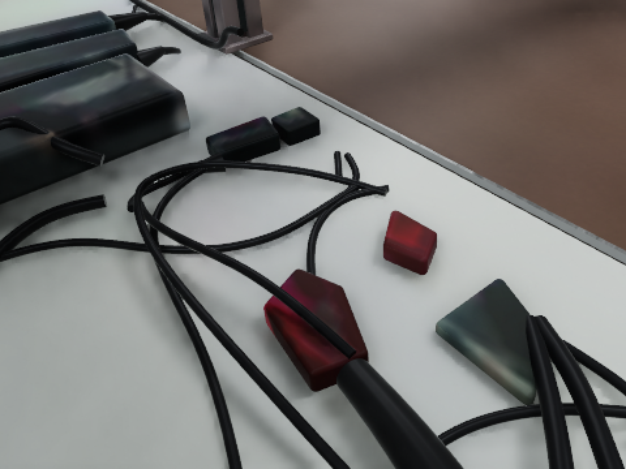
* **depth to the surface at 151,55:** 52.6 cm
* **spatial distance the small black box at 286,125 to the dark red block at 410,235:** 14.7 cm
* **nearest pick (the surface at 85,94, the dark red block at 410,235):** the dark red block at 410,235
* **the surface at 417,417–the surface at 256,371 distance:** 6.8 cm
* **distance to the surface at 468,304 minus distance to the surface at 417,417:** 5.9 cm
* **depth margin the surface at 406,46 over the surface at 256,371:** 29.4 cm
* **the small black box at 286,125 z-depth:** 42.0 cm
